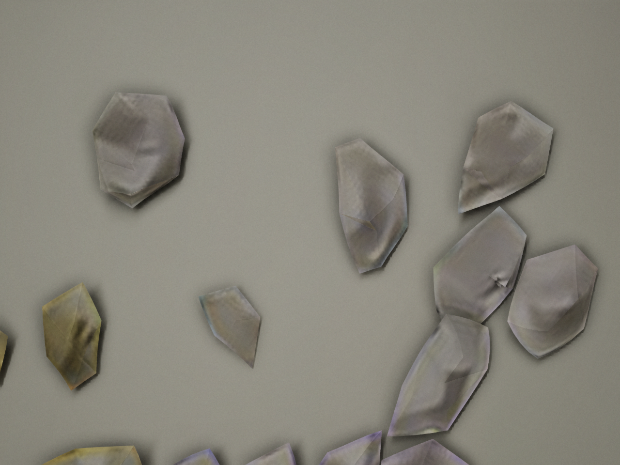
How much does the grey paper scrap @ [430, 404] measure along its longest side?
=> about 3.5 cm
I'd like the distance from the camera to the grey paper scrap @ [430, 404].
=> about 28.3 cm
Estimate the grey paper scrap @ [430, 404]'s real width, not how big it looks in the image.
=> about 1.8 cm
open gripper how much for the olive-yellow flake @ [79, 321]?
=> about 1.7 cm
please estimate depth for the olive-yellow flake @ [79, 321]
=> about 29.1 cm
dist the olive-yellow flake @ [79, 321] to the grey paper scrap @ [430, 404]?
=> about 9.7 cm
